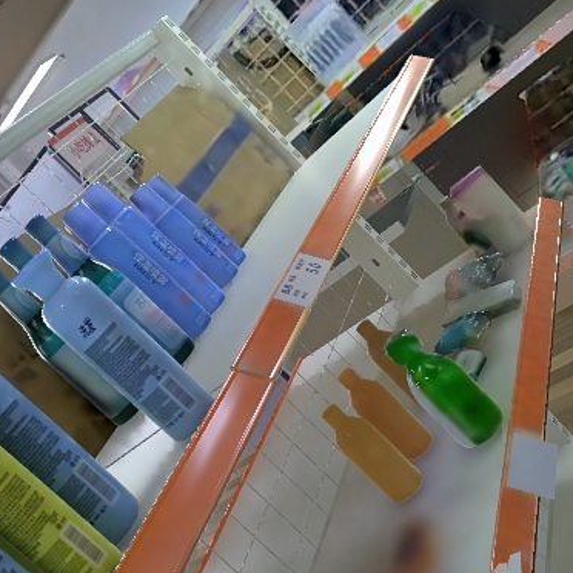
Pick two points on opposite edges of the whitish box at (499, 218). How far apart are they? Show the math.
Physical size ≈ 14.8 cm
Edges: (462, 178), (522, 244)
Apparent size = √((522 − 462)² + (244 − 178)²) = 89 px
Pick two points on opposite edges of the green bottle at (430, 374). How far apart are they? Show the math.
Physical size ≈ 16.9 cm
Edges: (391, 335), (491, 435)
Apparent size = √((491 − 391)² + (435 − 335)²) = 141 px
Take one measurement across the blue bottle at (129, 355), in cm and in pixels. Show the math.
Physical size ≈ 4.9 cm
Edges: (107, 380), (148, 336)
Apparent size = √((148 − 107)² + (380 − 336)²) = 60 px
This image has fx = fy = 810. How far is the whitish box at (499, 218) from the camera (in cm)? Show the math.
Depth = focal length × physical size ÷ apparent size = 810 × 14.8 ÷ 89 = 134.7 cm
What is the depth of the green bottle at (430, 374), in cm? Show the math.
Depth = focal length × physical size ÷ apparent size = 810 × 16.9 ÷ 141 = 97.1 cm
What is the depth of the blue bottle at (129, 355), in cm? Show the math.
Depth = focal length × physical size ÷ apparent size = 810 × 4.9 ÷ 60 = 66.2 cm
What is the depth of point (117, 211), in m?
1.019
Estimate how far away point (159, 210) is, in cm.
111.1
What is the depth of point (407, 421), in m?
1.066
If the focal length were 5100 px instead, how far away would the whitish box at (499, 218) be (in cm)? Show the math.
Depth = focal length × physical size ÷ apparent size = 5100 × 14.8 ÷ 89 = 848.1 cm
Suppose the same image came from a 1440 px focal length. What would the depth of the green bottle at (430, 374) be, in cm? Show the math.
Depth = focal length × physical size ÷ apparent size = 1440 × 16.9 ÷ 141 = 172.6 cm
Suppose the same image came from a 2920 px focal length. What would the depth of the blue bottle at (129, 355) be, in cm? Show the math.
Depth = focal length × physical size ÷ apparent size = 2920 × 4.9 ÷ 60 = 238.5 cm
